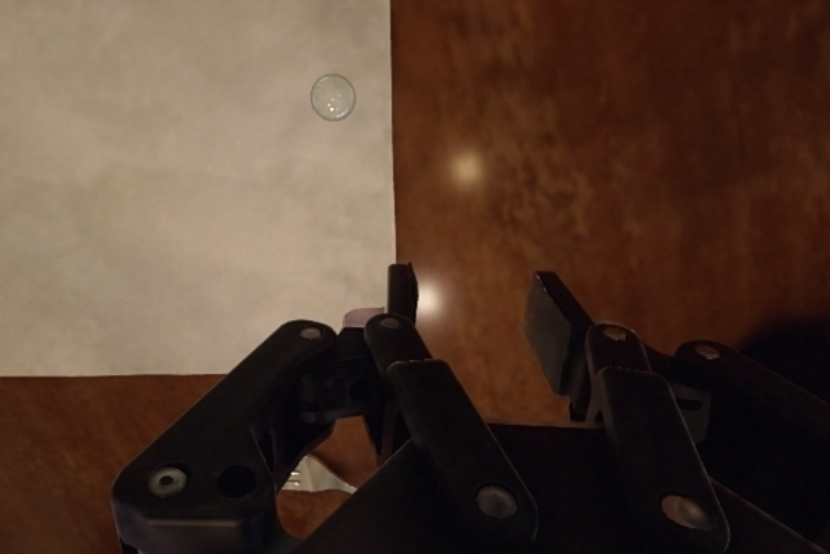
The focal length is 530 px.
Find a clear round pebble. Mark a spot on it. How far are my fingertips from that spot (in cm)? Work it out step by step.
Where the fingertips would meet: pixel (467, 293), depth ≈ 17.2 cm
Clear round pebble: pixel (324, 96), depth ≈ 20.3 cm
Ahead = object depth − fingertip depth = 20.3 − 17.2 = 3.1 cm
Right of the fingertips ≈ -4.8 cm
Down from the fingertips ≈ -7.3 cm
Distance = √(ahead² + right² + down²) = √(3.1² + (-4.8)² + (-7.3)²) = 9.3 cm
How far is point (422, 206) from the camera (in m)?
0.228
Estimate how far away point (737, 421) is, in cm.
11.8
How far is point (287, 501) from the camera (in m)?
0.291
